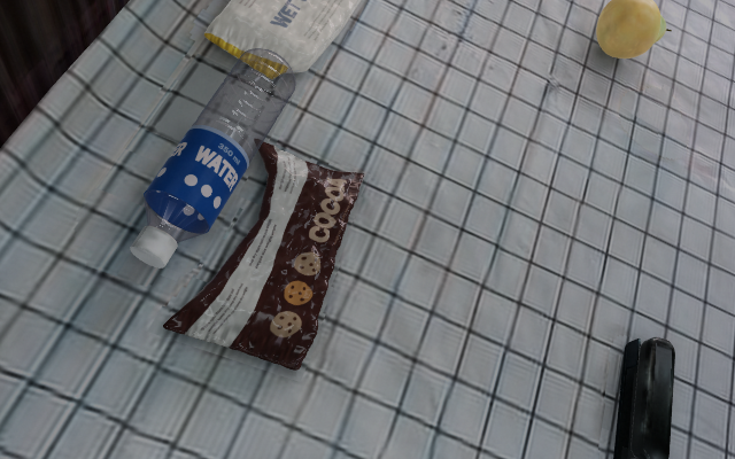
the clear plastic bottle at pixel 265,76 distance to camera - 22 inches
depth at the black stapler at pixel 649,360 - 21 inches
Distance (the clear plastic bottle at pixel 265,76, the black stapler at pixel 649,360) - 17 inches
